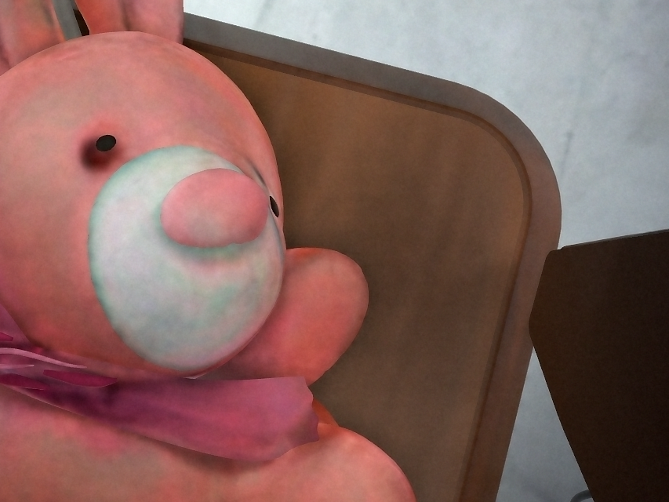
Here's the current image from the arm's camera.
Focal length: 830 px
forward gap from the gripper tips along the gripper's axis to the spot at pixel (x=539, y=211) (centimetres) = 1.4
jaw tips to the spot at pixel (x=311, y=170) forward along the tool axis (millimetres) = 14
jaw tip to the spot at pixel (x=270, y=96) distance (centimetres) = 2.5
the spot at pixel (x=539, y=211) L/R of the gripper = right
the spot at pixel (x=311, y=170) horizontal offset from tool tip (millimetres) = right: 12
